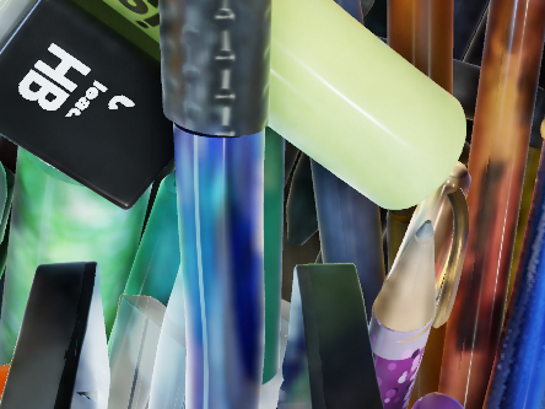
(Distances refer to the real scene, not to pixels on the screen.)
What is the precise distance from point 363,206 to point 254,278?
34mm

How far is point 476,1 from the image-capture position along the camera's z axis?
147 mm

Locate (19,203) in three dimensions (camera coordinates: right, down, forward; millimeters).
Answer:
(-35, 0, 133)

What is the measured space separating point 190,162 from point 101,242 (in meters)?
0.037

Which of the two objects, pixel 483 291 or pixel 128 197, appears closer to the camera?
pixel 128 197

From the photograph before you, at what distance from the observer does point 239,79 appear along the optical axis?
9.3 cm

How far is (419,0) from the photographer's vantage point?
0.420 ft

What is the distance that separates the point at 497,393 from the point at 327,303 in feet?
0.143

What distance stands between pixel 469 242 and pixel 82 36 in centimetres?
6.7

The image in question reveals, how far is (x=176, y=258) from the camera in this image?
13.4cm

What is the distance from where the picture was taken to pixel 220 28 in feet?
0.295

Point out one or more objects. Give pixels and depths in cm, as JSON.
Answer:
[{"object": "blue pen", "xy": [232, 63], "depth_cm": 9.2}, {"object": "highlighter", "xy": [356, 75], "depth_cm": 10.9}]

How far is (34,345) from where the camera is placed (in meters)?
0.100

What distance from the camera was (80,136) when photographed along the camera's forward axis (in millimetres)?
109

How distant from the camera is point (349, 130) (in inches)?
4.38

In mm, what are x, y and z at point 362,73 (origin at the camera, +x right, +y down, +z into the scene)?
(10, -15, 110)

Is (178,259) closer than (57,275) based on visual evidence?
No
